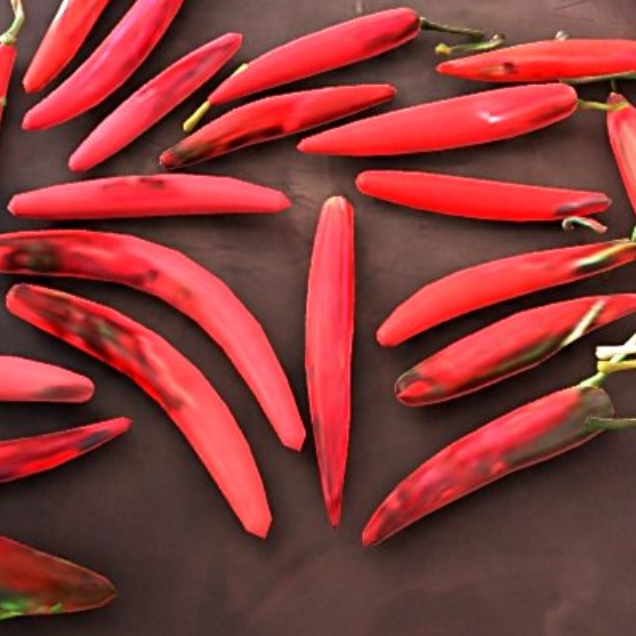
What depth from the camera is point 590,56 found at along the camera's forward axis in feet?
1.412

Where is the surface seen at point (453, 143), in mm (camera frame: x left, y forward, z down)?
(-56, 409, -73)

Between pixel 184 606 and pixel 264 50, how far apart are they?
0.791 ft

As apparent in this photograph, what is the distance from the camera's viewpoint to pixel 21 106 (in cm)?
41.3

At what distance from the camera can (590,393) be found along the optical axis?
0.348 m

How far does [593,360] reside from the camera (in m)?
0.377

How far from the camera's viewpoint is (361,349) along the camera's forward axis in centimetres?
37.2

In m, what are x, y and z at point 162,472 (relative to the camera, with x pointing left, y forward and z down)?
(0.053, 0.344, 0.052)

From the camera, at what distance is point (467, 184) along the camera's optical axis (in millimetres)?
393

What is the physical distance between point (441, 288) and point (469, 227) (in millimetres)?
43

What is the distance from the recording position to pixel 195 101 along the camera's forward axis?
0.421 m

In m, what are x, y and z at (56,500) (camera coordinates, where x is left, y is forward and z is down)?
(0.087, 0.336, 0.060)

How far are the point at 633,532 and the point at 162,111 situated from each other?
9.50 inches

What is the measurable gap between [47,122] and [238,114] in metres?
0.077

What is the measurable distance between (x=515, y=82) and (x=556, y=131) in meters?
0.032

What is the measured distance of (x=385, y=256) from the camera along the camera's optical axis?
392mm

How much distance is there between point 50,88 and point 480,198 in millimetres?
189

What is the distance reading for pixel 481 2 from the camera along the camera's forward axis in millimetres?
464
